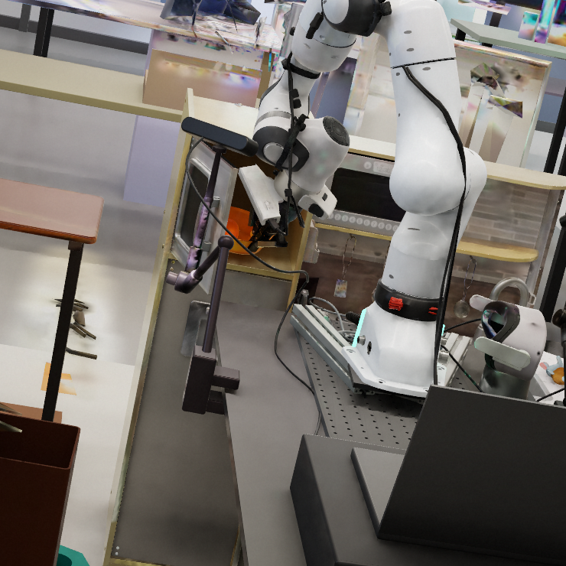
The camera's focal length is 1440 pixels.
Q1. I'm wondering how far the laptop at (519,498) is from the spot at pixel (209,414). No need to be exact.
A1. Best guess: 4 ft.

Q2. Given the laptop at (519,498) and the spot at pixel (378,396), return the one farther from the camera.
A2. That's the spot at pixel (378,396).

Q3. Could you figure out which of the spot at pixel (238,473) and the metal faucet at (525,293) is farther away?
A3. That's the metal faucet at (525,293).

